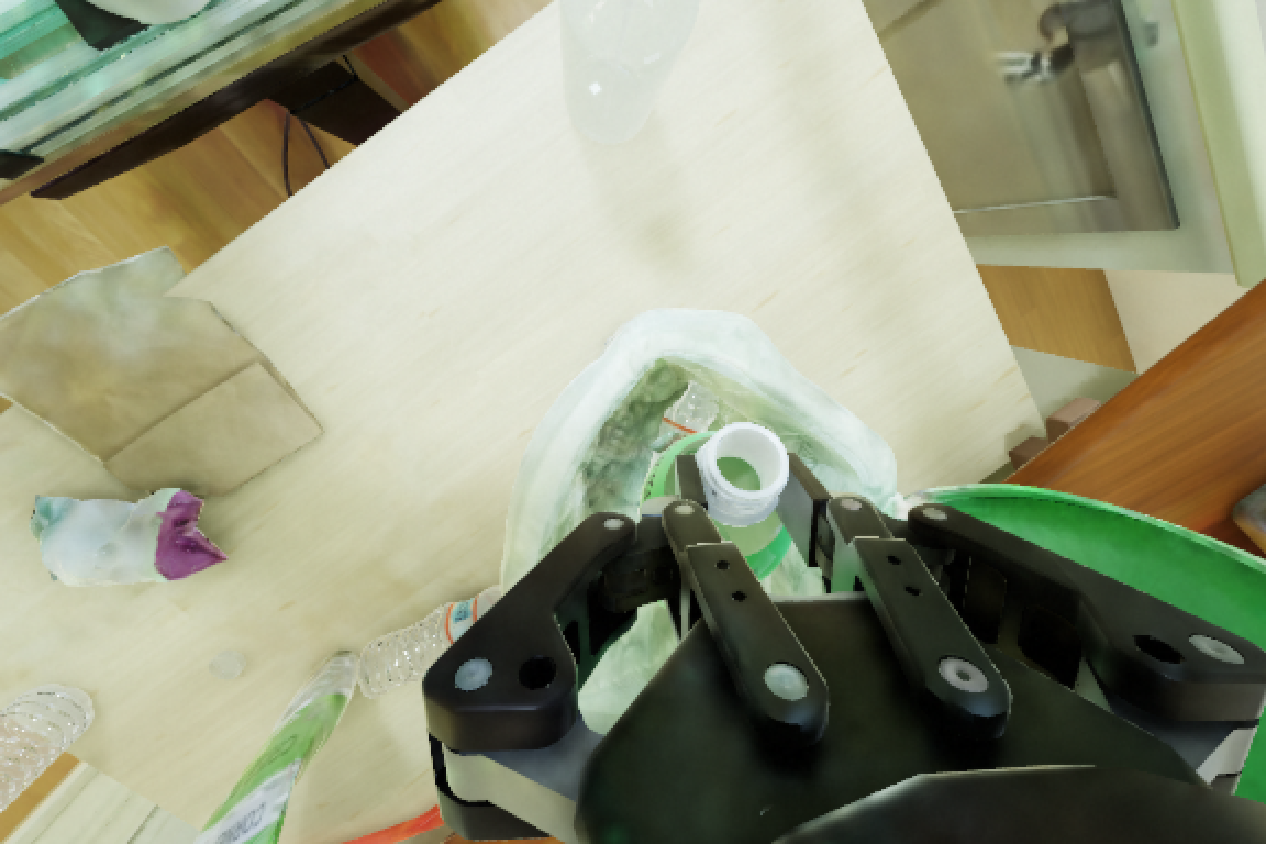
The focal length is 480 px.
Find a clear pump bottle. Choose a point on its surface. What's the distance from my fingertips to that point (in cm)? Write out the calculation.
Where the fingertips would meet: pixel (735, 480), depth ≈ 17.0 cm
Clear pump bottle: pixel (618, 71), depth ≈ 24.1 cm
Forward = object depth - fingertip depth = 24.1 - 17.0 = 7.1 cm
Right of the fingertips ≈ -4.6 cm
Down from the fingertips ≈ -19.1 cm
Straight-line distance = √(forward² + right² + down²) = √(7.1² + (-4.6)² + (-19.1)²) = 20.9 cm
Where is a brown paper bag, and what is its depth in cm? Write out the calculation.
Position in the image: (196, 401)
Edges: (79, 446), (223, 316)
Apparent span = √((223 - 79)² + (446 - 316)²) = 194 px
True span ≈ 17.3 cm
Depth = focal length · true span / apparent span = 480 · 17.3 / 194 = 42.8 cm
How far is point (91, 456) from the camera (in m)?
0.416
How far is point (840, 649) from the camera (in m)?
0.082
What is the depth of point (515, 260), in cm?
42.8
